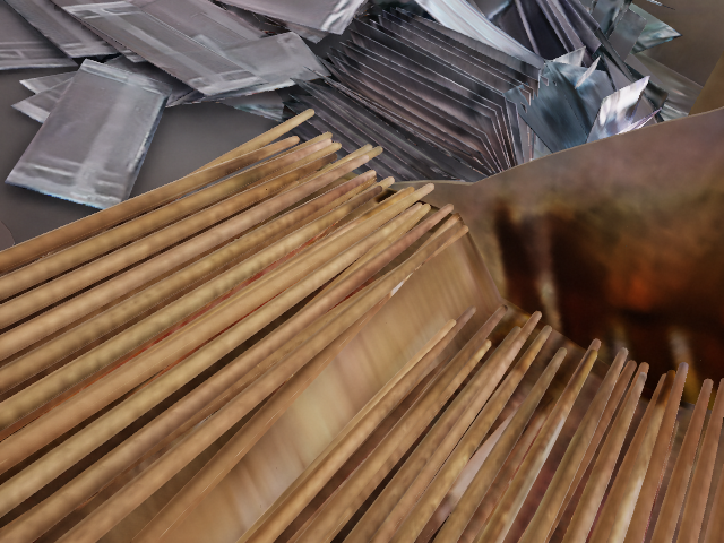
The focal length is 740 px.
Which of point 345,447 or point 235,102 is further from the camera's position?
point 235,102

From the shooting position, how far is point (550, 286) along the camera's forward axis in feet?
0.95

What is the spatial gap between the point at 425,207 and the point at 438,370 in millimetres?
61

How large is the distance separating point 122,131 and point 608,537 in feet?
0.93

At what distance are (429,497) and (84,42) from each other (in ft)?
1.10

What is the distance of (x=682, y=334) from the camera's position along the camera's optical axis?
0.27 metres

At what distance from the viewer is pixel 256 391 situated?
17.6cm

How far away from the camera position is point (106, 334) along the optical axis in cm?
18.3

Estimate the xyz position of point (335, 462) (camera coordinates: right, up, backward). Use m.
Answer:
(-0.007, -0.051, -0.198)

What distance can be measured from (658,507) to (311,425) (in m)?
0.11

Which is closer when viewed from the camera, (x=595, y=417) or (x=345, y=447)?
(x=345, y=447)

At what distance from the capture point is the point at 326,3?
1.563 feet

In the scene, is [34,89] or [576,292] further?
[34,89]

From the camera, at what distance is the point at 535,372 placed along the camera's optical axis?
27.0cm

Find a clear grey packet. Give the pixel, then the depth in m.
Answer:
(80,41), 0.414 m

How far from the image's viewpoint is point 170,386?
17.0 centimetres

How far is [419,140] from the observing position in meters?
0.40

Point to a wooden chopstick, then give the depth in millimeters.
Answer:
(635,490), 209 millimeters

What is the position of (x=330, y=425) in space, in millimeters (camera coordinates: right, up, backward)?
(-9, -44, -211)
